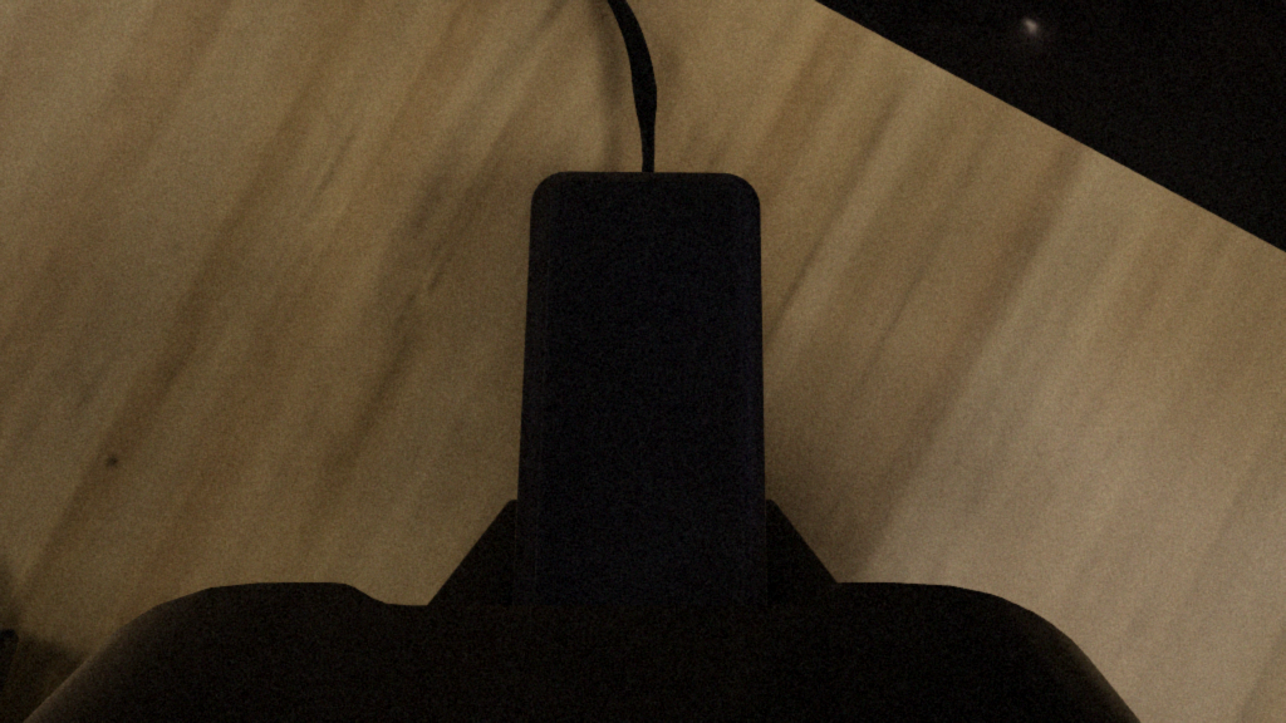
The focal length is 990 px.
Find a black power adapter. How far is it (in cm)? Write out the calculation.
Position in the image: (681, 350)
Edges: (522, 387), (763, 387)
Size in pixels = 763 - 522 = 241 px
Physical size ≈ 3.0 cm
Distance from the camera = focal length · physical size / size in pixels = 990 · 3.0 / 241 = 12.3 cm
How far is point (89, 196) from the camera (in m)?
0.190
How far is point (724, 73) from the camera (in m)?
0.191
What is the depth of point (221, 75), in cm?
19.0
